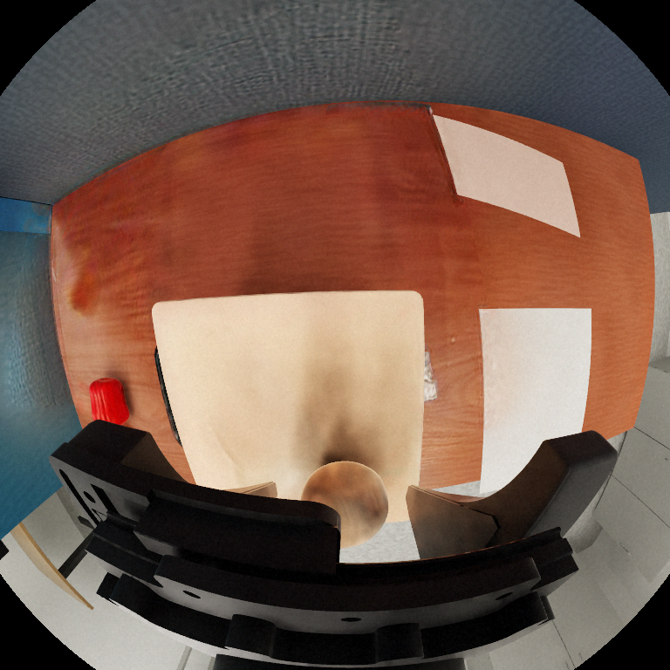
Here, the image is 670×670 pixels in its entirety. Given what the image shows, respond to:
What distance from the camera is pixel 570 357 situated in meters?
0.240

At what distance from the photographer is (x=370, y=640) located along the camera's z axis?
23mm

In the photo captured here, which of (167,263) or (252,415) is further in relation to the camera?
(167,263)

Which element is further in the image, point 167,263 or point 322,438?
point 167,263

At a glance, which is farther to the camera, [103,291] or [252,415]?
[103,291]

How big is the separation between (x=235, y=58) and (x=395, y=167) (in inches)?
6.45

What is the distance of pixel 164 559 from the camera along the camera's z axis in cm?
2.3

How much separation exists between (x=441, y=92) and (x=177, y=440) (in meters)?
0.412

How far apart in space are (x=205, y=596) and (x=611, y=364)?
1.407 feet

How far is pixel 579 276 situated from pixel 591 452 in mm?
296

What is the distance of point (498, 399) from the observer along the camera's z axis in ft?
0.823

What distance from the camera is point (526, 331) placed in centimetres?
23.7

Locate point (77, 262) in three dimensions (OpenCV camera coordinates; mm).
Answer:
(-320, -91, 241)

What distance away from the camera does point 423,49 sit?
0.127m

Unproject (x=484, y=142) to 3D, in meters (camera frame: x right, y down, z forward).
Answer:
(0.146, -0.187, 0.205)

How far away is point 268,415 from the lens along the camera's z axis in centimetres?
15.4

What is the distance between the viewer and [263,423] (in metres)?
0.155

